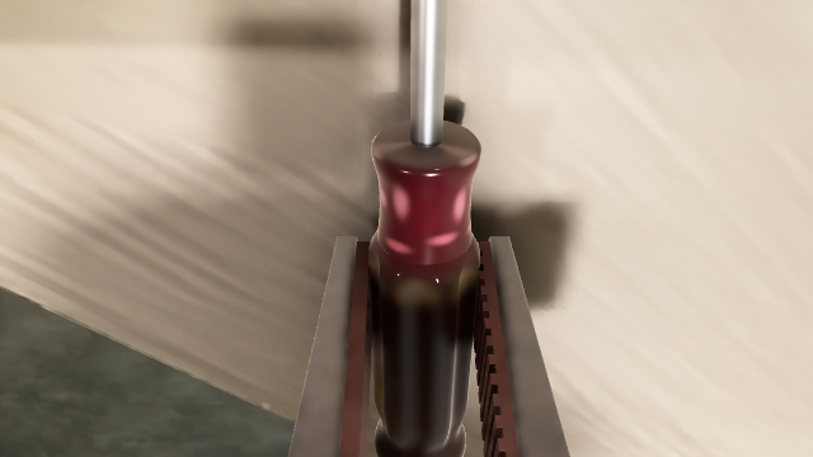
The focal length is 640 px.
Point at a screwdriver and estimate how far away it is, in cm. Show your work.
Pixel: (423, 251)
Endpoints: (378, 228), (471, 229)
Size in the image = sqrt((471 - 378)**2 + (229 - 228)**2) = 93 px
Physical size ~ 1.8 cm
Distance from the camera = focal length * physical size / size in the image = 640 * 1.8 / 93 = 12.4 cm
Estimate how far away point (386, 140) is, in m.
0.12
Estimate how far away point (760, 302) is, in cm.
16.2
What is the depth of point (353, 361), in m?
0.11
